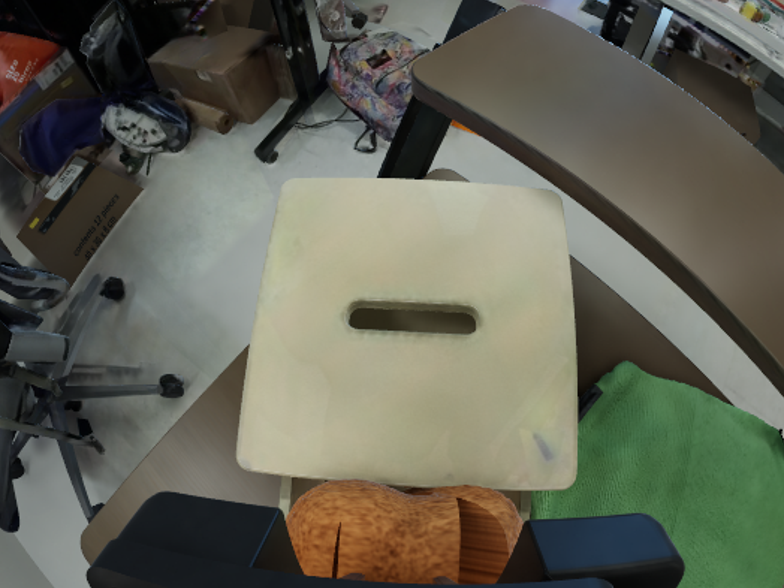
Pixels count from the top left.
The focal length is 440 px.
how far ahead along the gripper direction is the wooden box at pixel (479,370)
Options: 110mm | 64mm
64mm
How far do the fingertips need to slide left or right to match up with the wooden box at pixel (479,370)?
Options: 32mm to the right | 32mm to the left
32mm to the right
